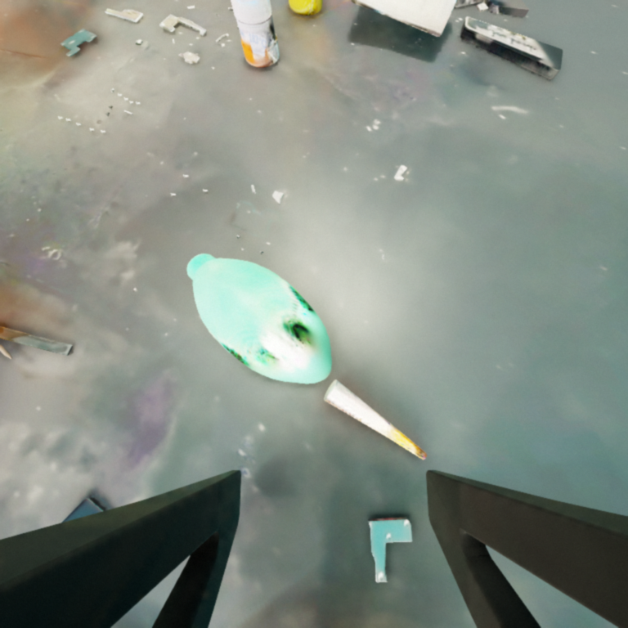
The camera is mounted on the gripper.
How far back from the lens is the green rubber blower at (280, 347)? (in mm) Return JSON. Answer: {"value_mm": 108}
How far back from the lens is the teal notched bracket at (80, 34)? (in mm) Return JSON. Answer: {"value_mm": 210}
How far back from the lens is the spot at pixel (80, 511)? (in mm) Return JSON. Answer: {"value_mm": 123}
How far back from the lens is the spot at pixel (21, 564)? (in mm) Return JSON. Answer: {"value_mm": 19}
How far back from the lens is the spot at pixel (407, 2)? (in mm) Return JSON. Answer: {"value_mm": 191}
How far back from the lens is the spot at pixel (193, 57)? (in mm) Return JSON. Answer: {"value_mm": 205}
